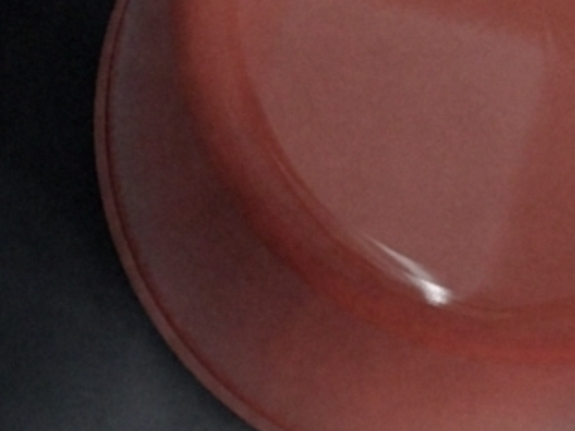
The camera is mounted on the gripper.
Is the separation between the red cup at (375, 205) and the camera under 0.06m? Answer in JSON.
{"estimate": false}
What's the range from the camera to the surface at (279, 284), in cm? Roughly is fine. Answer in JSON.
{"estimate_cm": 12}
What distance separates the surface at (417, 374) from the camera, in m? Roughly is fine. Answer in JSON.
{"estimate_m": 0.13}
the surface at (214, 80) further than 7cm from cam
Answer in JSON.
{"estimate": true}
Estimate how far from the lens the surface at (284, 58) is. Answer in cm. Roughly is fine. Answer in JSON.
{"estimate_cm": 12}
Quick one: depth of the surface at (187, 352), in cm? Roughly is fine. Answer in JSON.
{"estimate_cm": 16}
